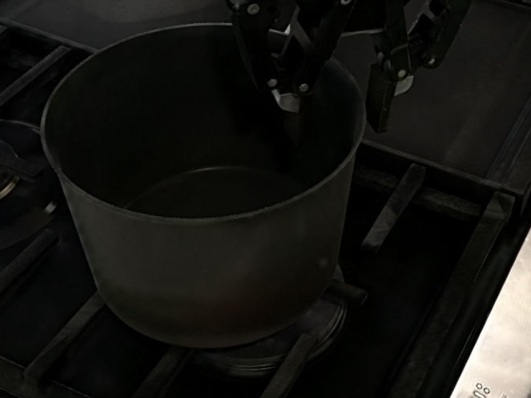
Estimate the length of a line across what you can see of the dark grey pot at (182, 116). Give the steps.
True size ≈ 18.9 cm
Edges: (159, 340), (223, 23)
Size in the image = √((223 − 159)² + (340 − 23)²) = 323 px
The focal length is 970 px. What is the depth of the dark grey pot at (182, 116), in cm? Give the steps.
Distance = focal length × true size / size in the image = 970 × 18.9 / 323 = 56.8 cm
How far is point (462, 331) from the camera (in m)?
0.575
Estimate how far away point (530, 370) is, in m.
0.559
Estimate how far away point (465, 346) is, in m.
0.567
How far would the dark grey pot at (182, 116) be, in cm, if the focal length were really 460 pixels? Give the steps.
Distance = focal length × true size / size in the image = 460 × 18.9 / 323 = 26.9 cm
